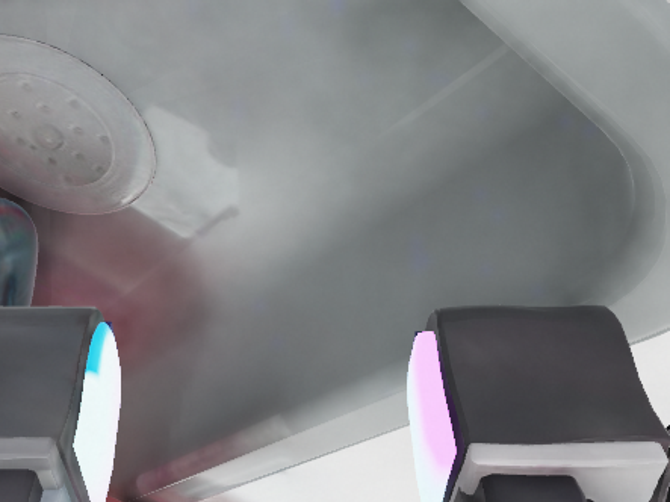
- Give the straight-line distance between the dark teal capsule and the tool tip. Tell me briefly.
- 131 mm in a straight line.
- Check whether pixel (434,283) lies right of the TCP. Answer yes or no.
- yes
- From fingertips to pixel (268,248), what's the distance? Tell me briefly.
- 105 mm.
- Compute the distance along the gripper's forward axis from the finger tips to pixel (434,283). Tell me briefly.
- 33 mm.
